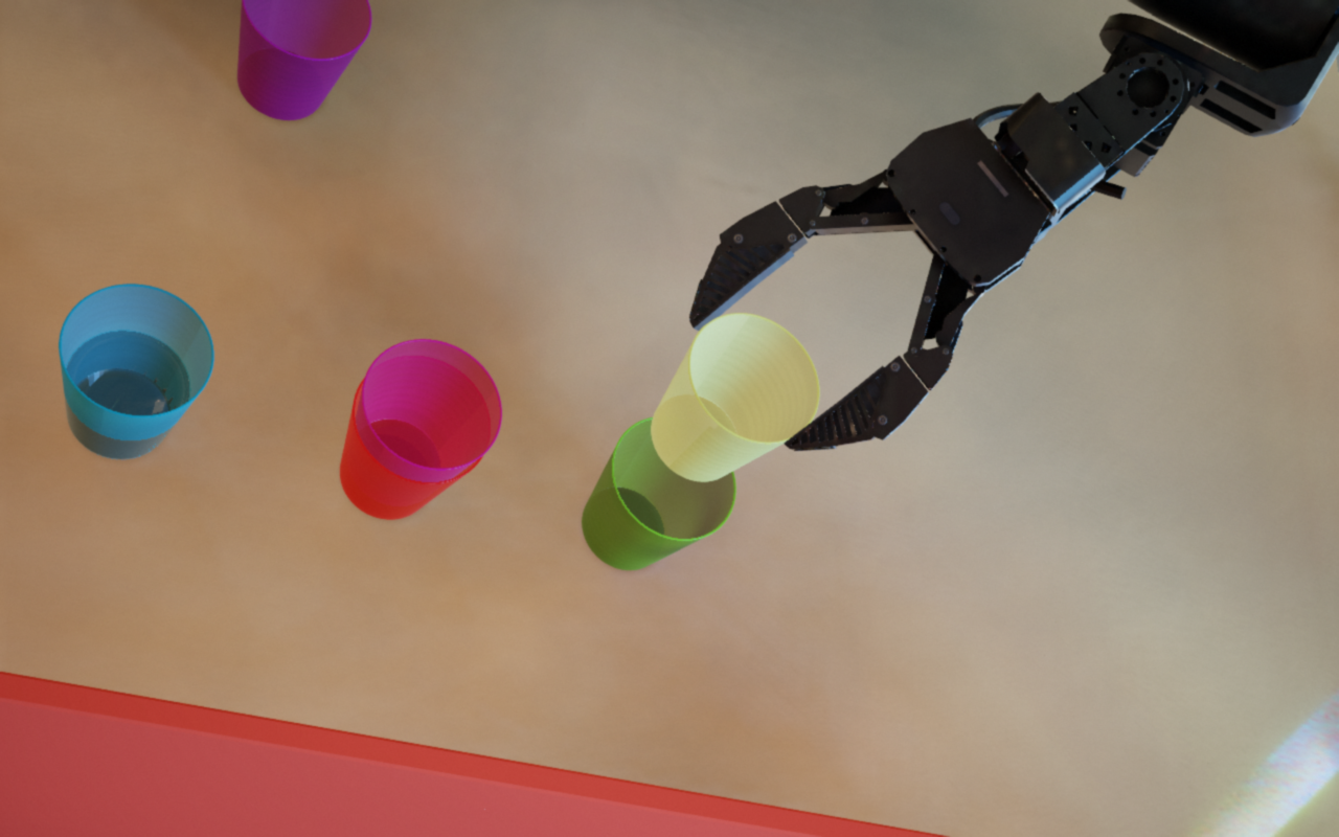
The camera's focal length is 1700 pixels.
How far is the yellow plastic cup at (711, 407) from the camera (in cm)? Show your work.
True span ≈ 10.0 cm
Edges: (655, 450), (800, 342)
Span in the image = √((800 − 655)² + (450 − 342)²) = 181 px
Depth = focal length × true span / span in the image = 1700 × 10.0 / 181 = 93.9 cm
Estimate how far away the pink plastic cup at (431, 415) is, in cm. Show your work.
True span ≈ 7.8 cm
Edges: (375, 359), (476, 460)
Span in the image = √((476 − 375)² + (460 − 359)²) = 143 px
Depth = focal length × true span / span in the image = 1700 × 7.8 / 143 = 92.7 cm
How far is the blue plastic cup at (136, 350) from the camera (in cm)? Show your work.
True span ≈ 9.3 cm
Edges: (128, 283), (148, 451)
Span in the image = √((148 − 128)² + (451 − 283)²) = 169 px
Depth = focal length × true span / span in the image = 1700 × 9.3 / 169 = 93.6 cm
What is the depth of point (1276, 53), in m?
0.860
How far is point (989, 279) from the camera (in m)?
0.848
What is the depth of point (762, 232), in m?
0.881
